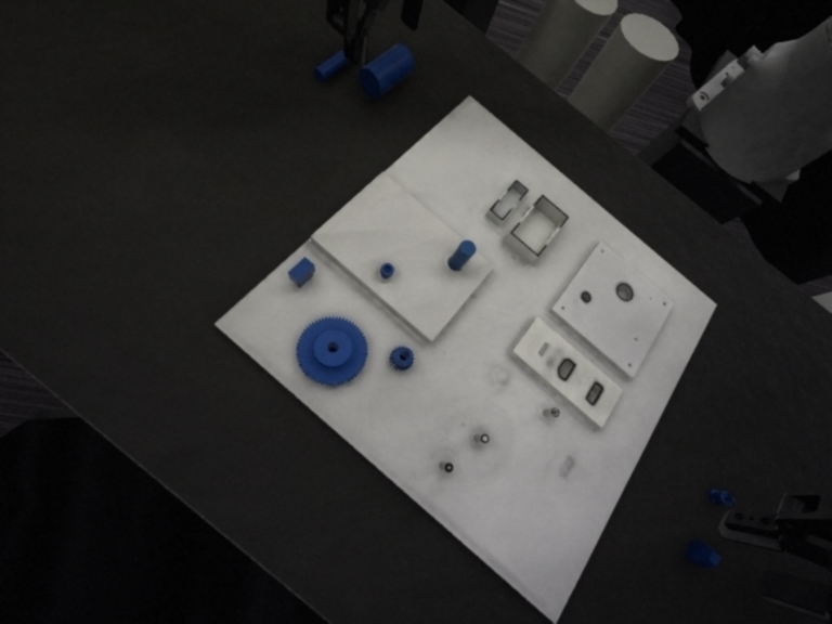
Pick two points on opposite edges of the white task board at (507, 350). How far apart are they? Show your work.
True span ≈ 38.0 cm
Opposite edges: (343, 207), (636, 464)
Span in the image = √((636 - 343)² + (464 - 207)²) = 390 px
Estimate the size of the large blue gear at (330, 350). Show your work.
True span ≈ 6.1 cm
Opposite edges: (297, 362), (366, 339)
Span in the image = √((366 - 297)² + (362 - 339)²) = 73 px
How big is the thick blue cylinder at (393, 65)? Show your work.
True span ≈ 6.5 cm
Opposite edges: (363, 88), (410, 53)
Span in the image = √((410 - 363)² + (88 - 53)²) = 59 px
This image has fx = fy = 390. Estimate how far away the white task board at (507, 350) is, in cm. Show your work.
Depth = focal length × true span / span in the image = 390 × 38.0 / 390 = 38.0 cm
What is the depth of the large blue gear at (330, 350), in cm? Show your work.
Depth = focal length × true span / span in the image = 390 × 6.1 / 73 = 32.6 cm
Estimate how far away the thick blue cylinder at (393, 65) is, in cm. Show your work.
Depth = focal length × true span / span in the image = 390 × 6.5 / 59 = 43.0 cm
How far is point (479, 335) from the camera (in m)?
0.39
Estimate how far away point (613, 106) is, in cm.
67.8
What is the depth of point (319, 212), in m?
0.39
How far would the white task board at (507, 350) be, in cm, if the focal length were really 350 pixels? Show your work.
Depth = focal length × true span / span in the image = 350 × 38.0 / 390 = 34.1 cm
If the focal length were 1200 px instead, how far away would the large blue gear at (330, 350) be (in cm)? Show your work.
Depth = focal length × true span / span in the image = 1200 × 6.1 / 73 = 100.3 cm
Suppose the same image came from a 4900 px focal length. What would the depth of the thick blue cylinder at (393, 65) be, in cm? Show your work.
Depth = focal length × true span / span in the image = 4900 × 6.5 / 59 = 539.8 cm
